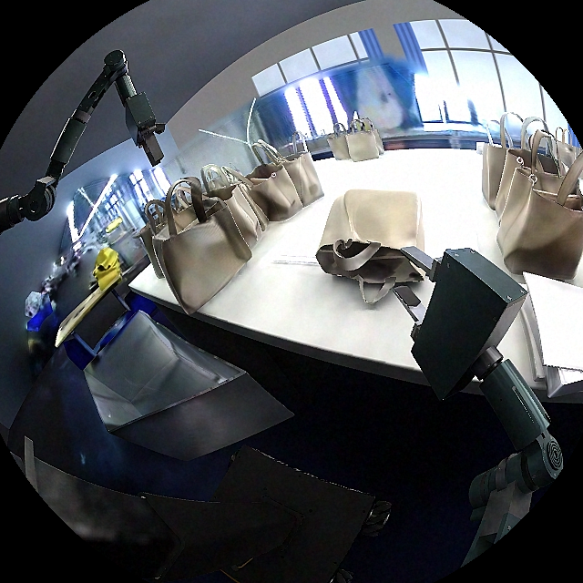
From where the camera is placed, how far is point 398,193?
0.496 m

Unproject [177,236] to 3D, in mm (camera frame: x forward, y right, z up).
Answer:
(540, -311, 150)

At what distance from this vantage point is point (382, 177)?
3.468 feet

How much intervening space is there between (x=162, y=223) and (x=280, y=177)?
57.9 centimetres

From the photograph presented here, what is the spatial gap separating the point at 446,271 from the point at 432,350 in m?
0.094

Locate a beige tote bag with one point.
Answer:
[373,226]

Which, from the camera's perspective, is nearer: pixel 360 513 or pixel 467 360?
pixel 467 360

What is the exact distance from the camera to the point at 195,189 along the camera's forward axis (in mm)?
514

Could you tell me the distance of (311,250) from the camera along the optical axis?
2.242 ft

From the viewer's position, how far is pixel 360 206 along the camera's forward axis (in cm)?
50.3

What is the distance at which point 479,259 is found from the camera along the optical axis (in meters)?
0.158

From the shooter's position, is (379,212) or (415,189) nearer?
(379,212)

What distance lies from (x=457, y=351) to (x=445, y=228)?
54.5 cm

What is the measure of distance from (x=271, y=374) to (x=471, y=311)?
924mm

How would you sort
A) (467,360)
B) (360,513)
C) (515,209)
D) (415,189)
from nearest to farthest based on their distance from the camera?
(467,360) < (515,209) < (360,513) < (415,189)

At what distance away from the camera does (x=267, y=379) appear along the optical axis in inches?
42.23

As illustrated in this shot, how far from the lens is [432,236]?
540 mm

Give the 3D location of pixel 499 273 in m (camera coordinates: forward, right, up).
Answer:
(0.137, 0.185, 0.016)
